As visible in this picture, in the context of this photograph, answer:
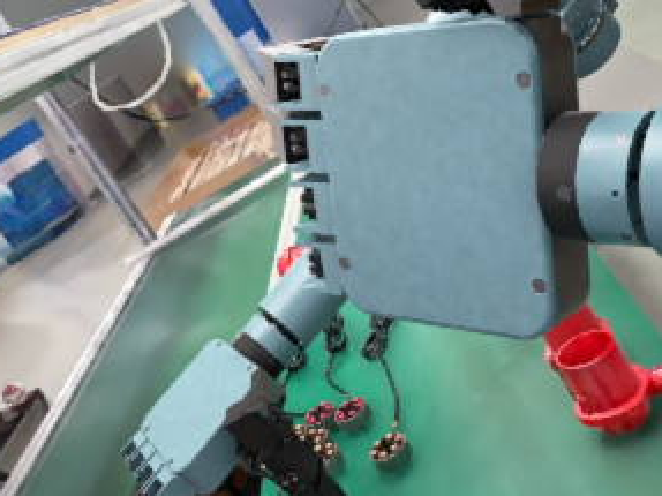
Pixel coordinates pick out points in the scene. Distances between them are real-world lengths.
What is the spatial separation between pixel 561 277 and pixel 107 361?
1446 mm

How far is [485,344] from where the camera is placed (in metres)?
0.909

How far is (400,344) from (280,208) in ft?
3.154

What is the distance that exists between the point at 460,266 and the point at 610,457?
0.404m

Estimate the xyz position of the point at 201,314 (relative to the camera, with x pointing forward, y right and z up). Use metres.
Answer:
(1.577, -0.224, -0.115)

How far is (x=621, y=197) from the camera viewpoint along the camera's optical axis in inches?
10.70

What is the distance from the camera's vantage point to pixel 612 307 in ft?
2.759

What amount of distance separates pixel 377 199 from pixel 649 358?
48.0 centimetres

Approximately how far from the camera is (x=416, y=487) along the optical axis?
0.765 metres

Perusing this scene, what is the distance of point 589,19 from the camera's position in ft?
2.593

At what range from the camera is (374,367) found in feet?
3.276

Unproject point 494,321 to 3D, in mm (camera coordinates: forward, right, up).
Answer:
(320, 56, -25)

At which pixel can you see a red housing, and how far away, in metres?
(623, 404), 0.663 metres

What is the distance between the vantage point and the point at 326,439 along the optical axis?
2.909 feet

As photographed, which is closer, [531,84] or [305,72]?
[531,84]

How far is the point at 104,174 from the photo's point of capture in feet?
7.352
